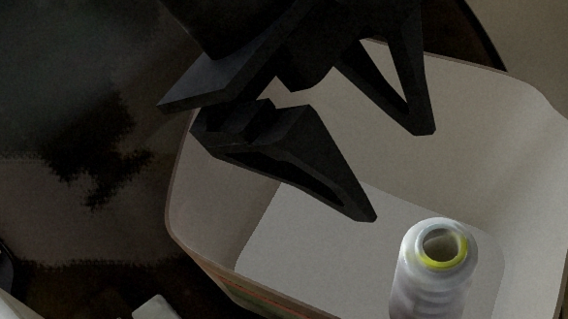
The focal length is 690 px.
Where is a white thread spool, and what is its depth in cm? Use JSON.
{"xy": [426, 297], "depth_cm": 36.1}
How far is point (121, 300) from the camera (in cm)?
49.1
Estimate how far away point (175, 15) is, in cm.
27.8
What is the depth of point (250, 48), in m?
0.262
